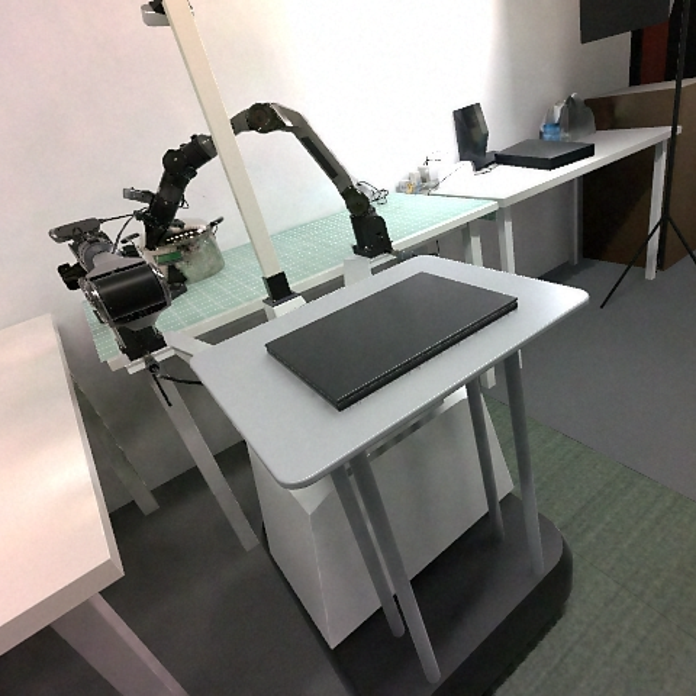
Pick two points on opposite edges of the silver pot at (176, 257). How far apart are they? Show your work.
Physical size ≈ 11.8 cm
Edges: (189, 239), (208, 277)
Size in the image = √((208 − 189)² + (277 − 239)²) = 42 px
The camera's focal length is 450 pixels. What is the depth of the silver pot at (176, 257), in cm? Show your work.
Depth = focal length × physical size / size in the image = 450 × 11.8 / 42 = 126.4 cm
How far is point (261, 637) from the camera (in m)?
1.150
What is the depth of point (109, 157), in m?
1.343
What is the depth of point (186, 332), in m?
1.041
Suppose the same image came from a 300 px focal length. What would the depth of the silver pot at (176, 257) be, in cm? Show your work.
Depth = focal length × physical size / size in the image = 300 × 11.8 / 42 = 84.3 cm
